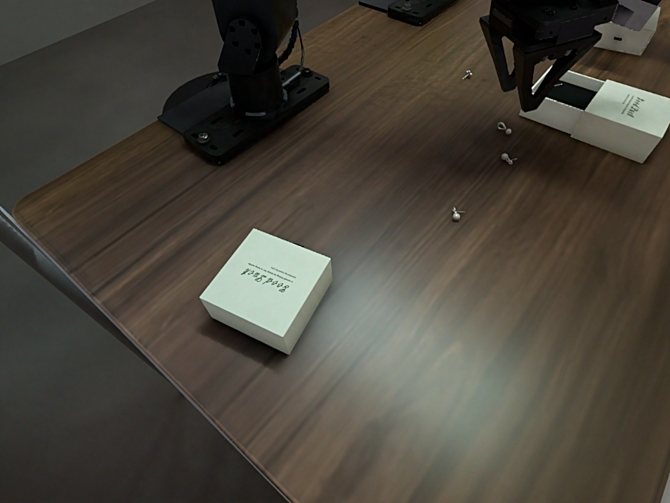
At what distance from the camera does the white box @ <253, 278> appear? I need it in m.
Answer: Approximately 0.316 m.
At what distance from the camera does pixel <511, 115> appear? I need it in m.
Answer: Approximately 0.485 m.
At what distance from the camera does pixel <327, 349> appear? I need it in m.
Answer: Approximately 0.315 m.
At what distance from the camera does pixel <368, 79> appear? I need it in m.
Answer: Approximately 0.545 m.
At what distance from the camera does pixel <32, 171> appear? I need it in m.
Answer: Approximately 1.580 m.
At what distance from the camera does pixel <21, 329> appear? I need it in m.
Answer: Approximately 1.161 m.
